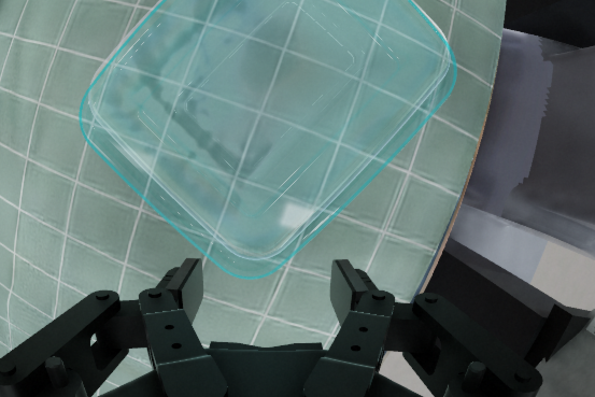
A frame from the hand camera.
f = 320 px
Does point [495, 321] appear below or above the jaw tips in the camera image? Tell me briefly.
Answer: In the camera image, point [495, 321] is below the jaw tips.
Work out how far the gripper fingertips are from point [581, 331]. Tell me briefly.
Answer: Around 32.1 cm to point [581, 331].
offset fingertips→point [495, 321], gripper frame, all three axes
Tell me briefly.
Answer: Move 24.8 cm right, 11.7 cm down and 10.2 cm forward.
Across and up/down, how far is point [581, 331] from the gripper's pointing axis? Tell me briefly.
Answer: Shift 30.4 cm right and 10.1 cm down.
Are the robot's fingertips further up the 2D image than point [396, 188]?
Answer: No.
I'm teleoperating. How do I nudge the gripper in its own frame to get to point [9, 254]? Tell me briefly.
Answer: You'd move 19.7 cm left, 1.7 cm down and 3.7 cm forward.
